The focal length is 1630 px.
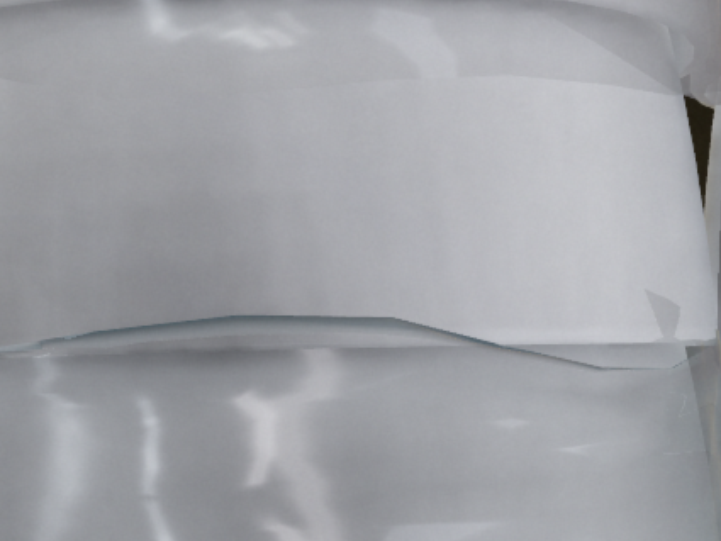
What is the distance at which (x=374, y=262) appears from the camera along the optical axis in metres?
0.158

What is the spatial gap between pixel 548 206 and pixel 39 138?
52mm

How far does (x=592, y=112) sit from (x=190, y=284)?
0.158 feet

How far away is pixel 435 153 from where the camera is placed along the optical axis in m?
0.162

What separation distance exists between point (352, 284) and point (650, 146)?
4.4cm

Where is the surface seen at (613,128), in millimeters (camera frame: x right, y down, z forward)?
(27, -15, 176)

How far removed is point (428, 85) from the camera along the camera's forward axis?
16.3 centimetres

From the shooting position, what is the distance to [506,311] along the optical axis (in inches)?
6.40

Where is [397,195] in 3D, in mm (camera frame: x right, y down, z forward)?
(4, -7, 159)

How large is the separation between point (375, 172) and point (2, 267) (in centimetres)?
3.8

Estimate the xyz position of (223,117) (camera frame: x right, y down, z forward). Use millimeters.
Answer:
(-13, -15, 158)

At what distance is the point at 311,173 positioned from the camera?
0.158 m

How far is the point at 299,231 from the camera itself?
0.514 ft

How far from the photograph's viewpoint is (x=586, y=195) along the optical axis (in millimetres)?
171

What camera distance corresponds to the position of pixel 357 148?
15.9 cm

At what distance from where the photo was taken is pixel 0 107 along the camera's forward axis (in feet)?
0.532

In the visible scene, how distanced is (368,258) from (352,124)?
13 mm
